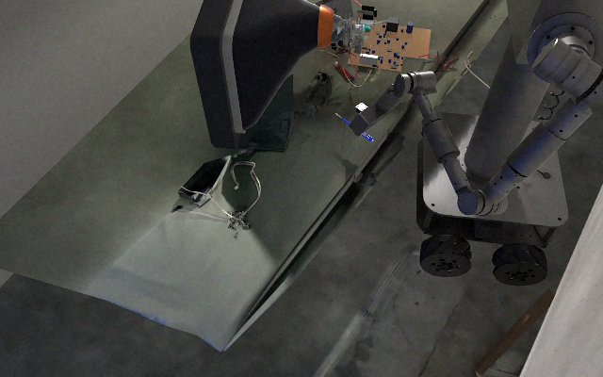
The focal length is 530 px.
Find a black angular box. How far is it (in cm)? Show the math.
Pixel: (199, 181)
Edge pixels: (189, 199), (230, 155)
Span in pixels = sqrt((230 - 189)^2 + (199 - 155)^2) = 60 px
Actual span: about 19.2 cm
Distance = focal length * actual span / span in pixels = 530 * 19.2 / 60 = 169.6 cm
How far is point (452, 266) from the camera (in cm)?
190.6
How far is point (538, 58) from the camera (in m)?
1.10
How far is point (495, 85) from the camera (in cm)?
162.1
